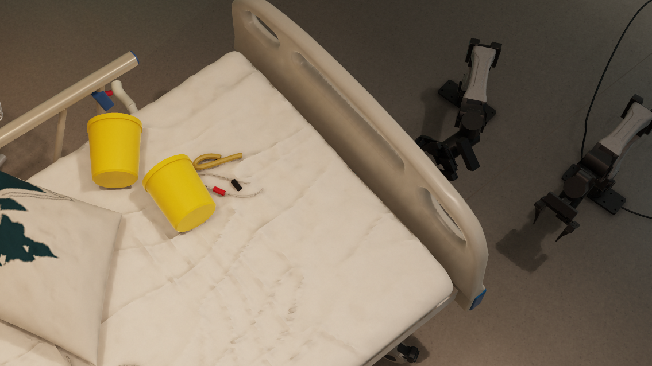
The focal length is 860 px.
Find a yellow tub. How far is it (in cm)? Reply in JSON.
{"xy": [189, 209], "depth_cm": 193.5}
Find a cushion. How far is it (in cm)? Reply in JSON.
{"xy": [68, 248], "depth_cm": 187.0}
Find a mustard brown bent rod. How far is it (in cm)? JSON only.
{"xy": [212, 155], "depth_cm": 211.0}
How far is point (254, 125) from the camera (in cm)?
217.8
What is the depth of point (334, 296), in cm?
194.3
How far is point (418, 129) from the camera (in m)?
2.890
